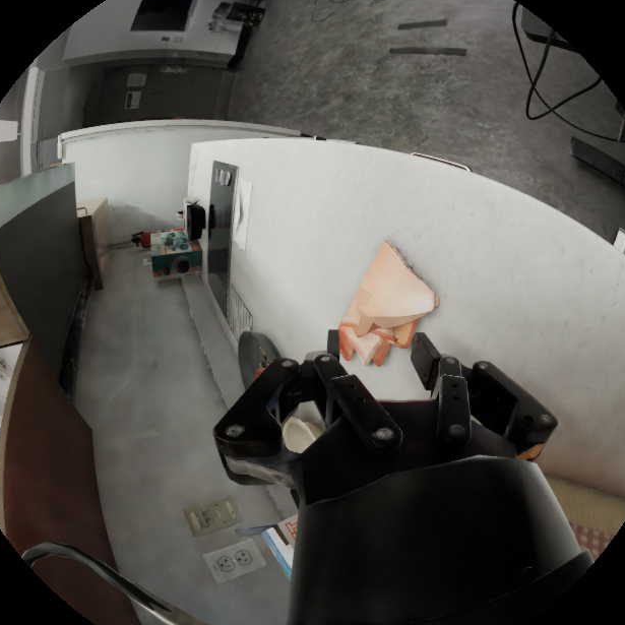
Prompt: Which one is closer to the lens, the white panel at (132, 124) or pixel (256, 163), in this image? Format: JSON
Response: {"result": "pixel (256, 163)"}

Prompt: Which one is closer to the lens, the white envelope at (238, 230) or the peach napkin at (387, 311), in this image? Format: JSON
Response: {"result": "peach napkin"}

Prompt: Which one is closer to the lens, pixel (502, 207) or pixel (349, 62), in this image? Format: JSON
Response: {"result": "pixel (502, 207)"}

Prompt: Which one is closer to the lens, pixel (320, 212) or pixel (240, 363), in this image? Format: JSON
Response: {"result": "pixel (320, 212)"}

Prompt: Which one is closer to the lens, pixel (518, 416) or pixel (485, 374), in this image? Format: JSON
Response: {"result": "pixel (518, 416)"}

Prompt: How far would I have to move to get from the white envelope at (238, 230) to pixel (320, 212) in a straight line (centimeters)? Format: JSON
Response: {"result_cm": 35}

